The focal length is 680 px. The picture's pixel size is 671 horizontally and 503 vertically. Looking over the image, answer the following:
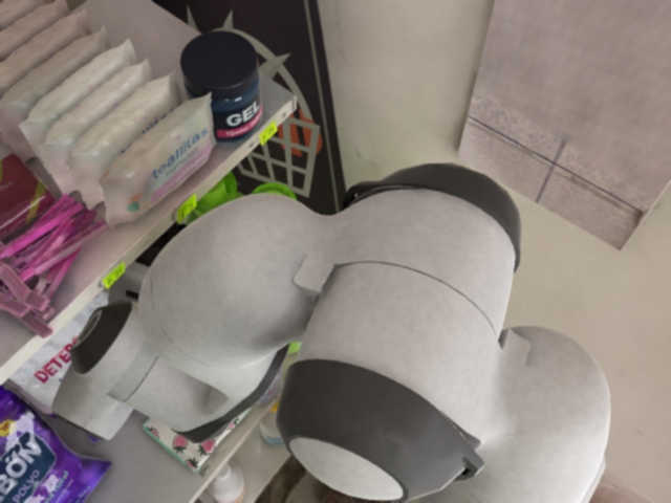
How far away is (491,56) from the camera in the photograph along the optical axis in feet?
2.281

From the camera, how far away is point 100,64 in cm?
67.9

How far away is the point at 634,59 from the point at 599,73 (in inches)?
1.53

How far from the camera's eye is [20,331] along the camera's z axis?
0.634 m

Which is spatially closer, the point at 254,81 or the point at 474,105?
the point at 254,81

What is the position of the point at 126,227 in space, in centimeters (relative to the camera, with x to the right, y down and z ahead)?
(-21.2, -2.4, 69.1)

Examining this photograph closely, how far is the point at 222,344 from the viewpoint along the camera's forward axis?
1.438 feet

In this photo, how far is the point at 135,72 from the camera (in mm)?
678

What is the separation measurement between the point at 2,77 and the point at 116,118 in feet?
0.414

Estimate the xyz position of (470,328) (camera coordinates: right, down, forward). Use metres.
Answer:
(0.074, 0.042, 0.374)

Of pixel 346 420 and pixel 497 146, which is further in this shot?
pixel 497 146

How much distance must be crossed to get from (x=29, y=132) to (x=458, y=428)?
19.94 inches

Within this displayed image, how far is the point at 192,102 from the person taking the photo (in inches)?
26.12

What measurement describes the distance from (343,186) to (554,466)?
0.642 meters

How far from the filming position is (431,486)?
36.2 centimetres

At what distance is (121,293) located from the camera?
77.6 centimetres

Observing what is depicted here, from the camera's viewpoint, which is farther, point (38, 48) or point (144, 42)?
point (144, 42)
